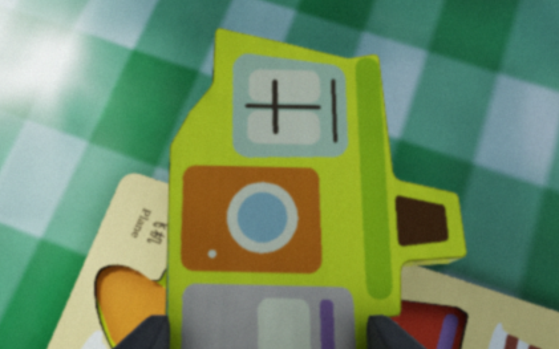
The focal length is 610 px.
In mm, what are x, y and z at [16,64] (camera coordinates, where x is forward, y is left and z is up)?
(221, 97, 40)

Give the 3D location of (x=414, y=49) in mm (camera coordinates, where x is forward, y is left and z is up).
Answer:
(225, -49, 46)

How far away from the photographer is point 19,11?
22.9cm

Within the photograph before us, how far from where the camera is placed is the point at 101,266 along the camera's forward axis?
193 mm

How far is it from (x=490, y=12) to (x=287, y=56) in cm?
15.2

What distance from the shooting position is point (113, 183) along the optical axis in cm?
20.8

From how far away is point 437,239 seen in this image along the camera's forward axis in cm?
9.7

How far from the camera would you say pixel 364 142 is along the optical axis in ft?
0.331

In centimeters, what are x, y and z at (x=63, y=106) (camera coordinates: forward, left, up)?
(21.6, 7.8, 2.4)

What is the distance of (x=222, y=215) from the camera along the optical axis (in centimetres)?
9.7

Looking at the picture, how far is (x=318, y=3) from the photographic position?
0.759 feet

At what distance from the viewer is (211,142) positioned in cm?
10.0

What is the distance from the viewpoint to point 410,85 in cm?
22.1
